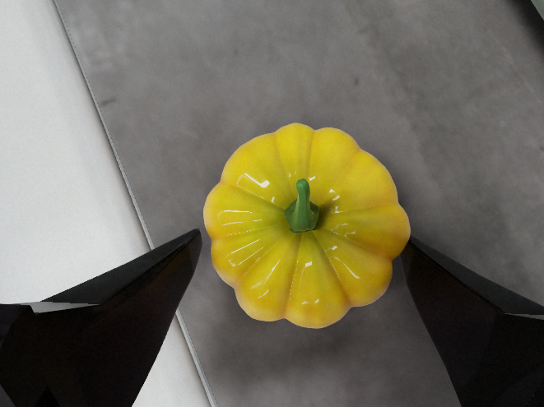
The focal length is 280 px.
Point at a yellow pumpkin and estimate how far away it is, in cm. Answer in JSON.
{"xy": [282, 255], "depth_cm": 9.1}
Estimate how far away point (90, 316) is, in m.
0.071
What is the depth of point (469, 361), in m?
0.084
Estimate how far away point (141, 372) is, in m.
0.089
